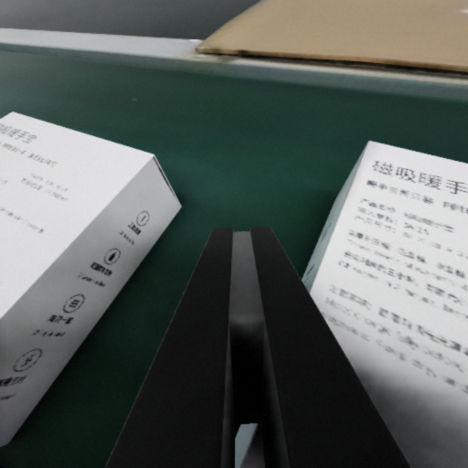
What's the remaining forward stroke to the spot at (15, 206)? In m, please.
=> approximately 0.026 m
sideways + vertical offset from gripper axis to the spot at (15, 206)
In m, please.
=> left 0.100 m, up 0.015 m
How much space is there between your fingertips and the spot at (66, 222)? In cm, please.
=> approximately 7.4 cm
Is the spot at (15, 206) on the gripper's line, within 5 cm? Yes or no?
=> no
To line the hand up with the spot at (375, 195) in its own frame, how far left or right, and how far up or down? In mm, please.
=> right 49 mm, up 22 mm
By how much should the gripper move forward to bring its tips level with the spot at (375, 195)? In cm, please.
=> approximately 1.6 cm
